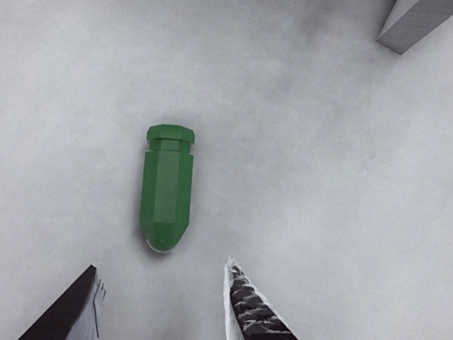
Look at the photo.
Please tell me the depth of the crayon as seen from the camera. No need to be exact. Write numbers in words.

Five inches.

